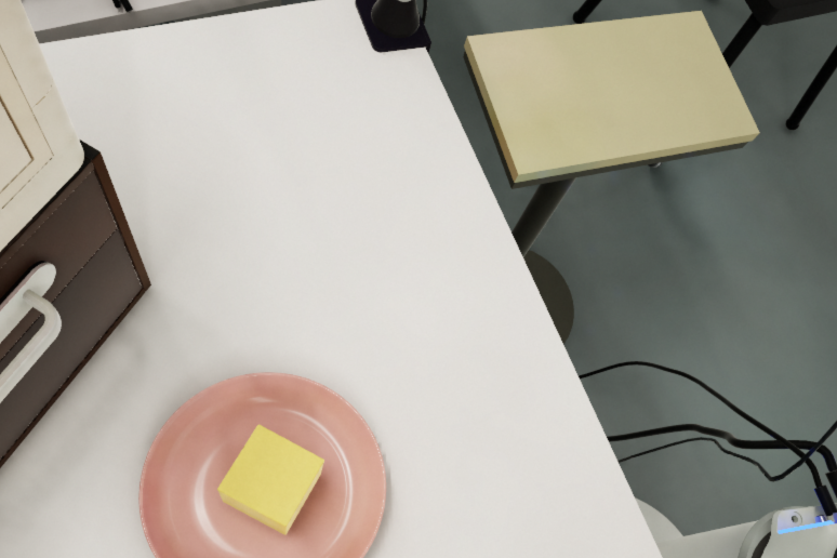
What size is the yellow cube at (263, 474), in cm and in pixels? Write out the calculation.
Actual span ≈ 6.5 cm
Edge pixels: (235, 459), (306, 499)
Apparent span = sqrt((306 - 235)^2 + (499 - 459)^2) = 81 px
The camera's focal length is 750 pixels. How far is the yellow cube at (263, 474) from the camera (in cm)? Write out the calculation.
Depth = focal length * actual span / apparent span = 750 * 6.5 / 81 = 60.2 cm
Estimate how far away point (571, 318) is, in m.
1.611
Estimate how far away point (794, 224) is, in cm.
185.9
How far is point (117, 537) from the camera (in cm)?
60.3
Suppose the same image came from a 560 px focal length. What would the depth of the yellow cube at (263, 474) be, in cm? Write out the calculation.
Depth = focal length * actual span / apparent span = 560 * 6.5 / 81 = 44.9 cm
